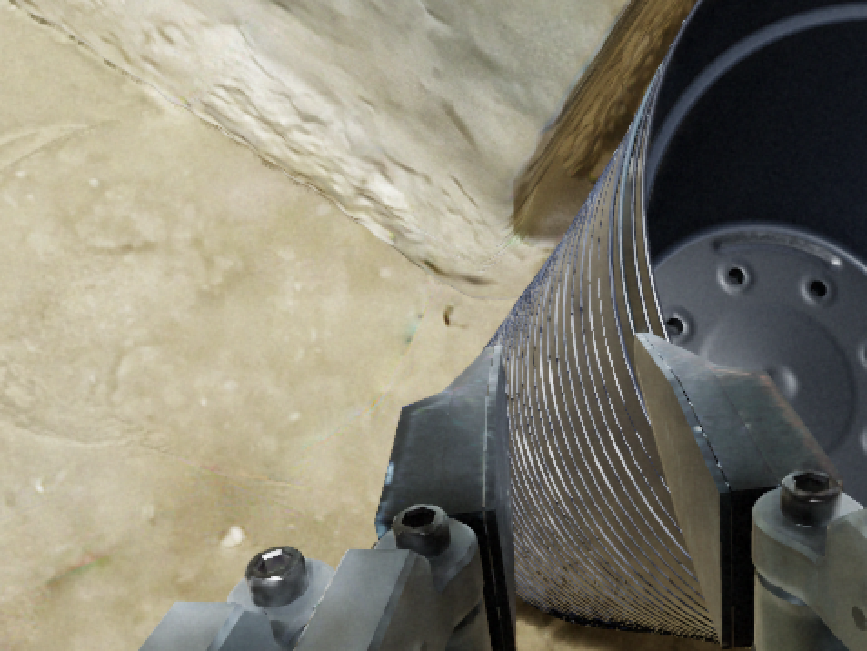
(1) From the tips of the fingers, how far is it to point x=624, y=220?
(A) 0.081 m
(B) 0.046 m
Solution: (A) 0.081 m
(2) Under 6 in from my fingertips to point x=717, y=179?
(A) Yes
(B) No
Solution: (B) No
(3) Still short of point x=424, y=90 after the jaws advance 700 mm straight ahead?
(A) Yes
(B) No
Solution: (B) No
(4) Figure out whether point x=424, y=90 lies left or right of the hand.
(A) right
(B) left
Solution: (B) left
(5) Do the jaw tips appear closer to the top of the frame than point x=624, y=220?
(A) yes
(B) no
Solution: (B) no
